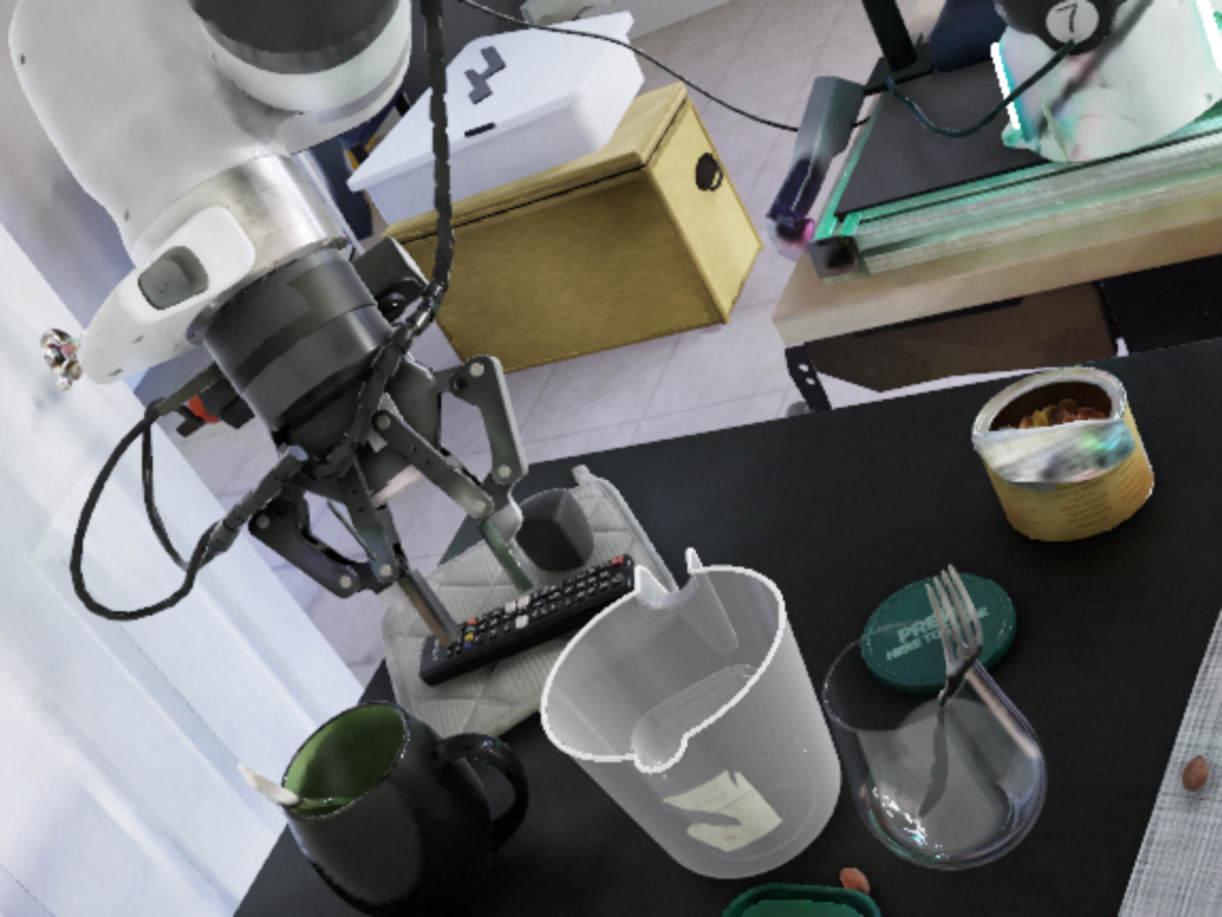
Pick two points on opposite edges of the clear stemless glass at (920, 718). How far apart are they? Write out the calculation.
Real span ≈ 11.5 cm
Edges: (876, 630), (991, 861)
Apparent span = √((991 − 876)² + (861 − 630)²) = 258 px
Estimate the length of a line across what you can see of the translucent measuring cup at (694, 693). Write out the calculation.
Real span ≈ 15.8 cm
Edges: (606, 609), (827, 820)
Apparent span = √((827 − 606)² + (820 − 609)²) = 306 px
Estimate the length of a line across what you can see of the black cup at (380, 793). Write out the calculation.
Real span ≈ 13.0 cm
Edges: (305, 741), (487, 866)
Apparent span = √((487 − 305)² + (866 − 741)²) = 221 px
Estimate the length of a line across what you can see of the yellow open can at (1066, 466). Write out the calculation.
Real span ≈ 10.5 cm
Edges: (1034, 375), (1092, 539)
Apparent span = √((1092 − 1034)² + (539 − 375)²) = 174 px
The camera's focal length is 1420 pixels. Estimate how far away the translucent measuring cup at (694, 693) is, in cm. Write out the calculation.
Depth = focal length × real span ÷ apparent span = 1420 × 15.8 ÷ 306 = 73.3 cm
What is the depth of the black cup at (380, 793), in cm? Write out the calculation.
Depth = focal length × real span ÷ apparent span = 1420 × 13.0 ÷ 221 = 83.5 cm
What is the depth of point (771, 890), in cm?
72.1
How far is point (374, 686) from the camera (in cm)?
105.9
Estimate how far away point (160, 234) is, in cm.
62.8
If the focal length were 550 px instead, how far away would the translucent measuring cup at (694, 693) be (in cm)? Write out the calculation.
Depth = focal length × real span ÷ apparent span = 550 × 15.8 ÷ 306 = 28.4 cm
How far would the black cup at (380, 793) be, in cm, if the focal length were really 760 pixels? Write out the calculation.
Depth = focal length × real span ÷ apparent span = 760 × 13.0 ÷ 221 = 44.7 cm
